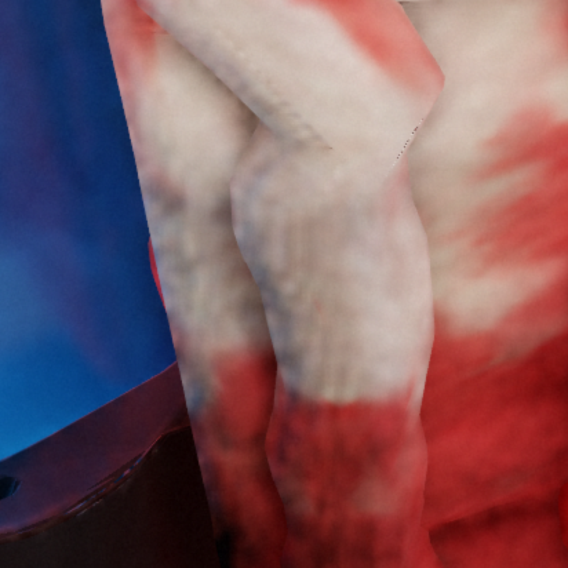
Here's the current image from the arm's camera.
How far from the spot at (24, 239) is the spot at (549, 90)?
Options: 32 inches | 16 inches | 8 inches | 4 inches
8 inches
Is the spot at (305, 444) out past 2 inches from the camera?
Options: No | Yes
Yes
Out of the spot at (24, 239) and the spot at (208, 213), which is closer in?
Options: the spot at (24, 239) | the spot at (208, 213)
the spot at (208, 213)
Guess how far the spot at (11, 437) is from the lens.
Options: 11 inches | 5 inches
11 inches
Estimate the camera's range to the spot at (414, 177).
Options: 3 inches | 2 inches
3 inches
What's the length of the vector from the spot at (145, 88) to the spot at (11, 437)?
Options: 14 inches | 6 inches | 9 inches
9 inches
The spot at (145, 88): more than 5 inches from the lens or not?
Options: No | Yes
No
